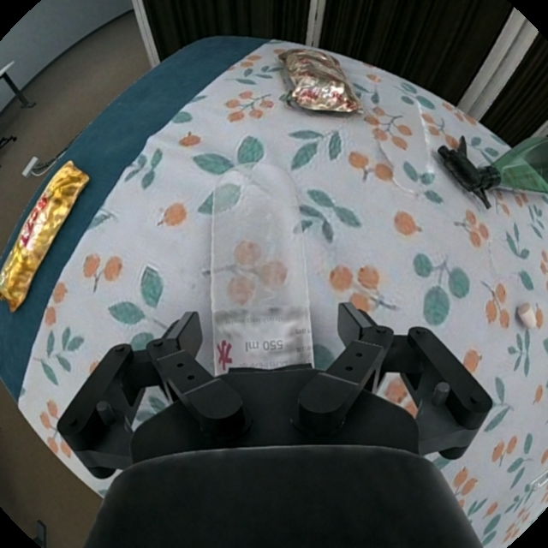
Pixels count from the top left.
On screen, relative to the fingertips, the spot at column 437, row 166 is higher.
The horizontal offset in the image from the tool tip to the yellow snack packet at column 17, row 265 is 286 mm to the left.
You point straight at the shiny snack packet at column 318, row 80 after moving 60 mm to the right and 230 mm up.
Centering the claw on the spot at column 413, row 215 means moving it 144 mm to the right and 68 mm up.
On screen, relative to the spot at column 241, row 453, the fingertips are higher.
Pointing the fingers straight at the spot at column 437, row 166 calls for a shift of 204 mm to the right and 132 mm up.
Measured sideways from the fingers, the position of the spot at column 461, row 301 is 184 mm to the right.
